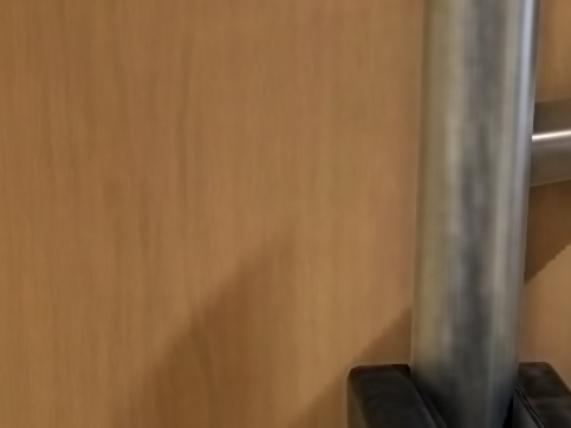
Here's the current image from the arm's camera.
Identify the one closer to the camera: the surface at (382,318) or the surface at (28,310).
(A) the surface at (28,310)
(B) the surface at (382,318)
Answer: B
Distance of the surface at (381,64) from the lens?
(A) 206 mm
(B) 141 mm
Answer: A
Pick the farther one: the surface at (161,413) or the surface at (363,201).
(A) the surface at (161,413)
(B) the surface at (363,201)
Answer: A
